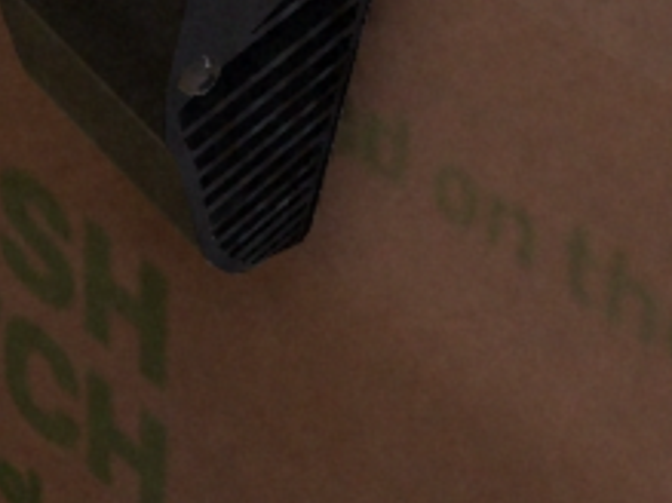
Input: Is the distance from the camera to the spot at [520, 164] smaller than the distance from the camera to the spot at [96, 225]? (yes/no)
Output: Yes
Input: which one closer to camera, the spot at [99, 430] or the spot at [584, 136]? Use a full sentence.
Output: For the spot at [99, 430] versus the spot at [584, 136], closer to the camera is the spot at [584, 136].
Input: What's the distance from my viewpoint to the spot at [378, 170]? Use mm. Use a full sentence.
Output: The spot at [378, 170] appears at a camera distance of 233 millimeters.
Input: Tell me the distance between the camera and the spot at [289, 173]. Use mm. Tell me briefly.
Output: The depth of the spot at [289, 173] is 231 millimeters.
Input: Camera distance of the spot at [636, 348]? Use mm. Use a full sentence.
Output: From the viewpoint of this photo, the spot at [636, 348] is 218 millimeters away.
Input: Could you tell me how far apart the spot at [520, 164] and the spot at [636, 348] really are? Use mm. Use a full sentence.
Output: The direct distance between the spot at [520, 164] and the spot at [636, 348] works out to 19 millimeters.
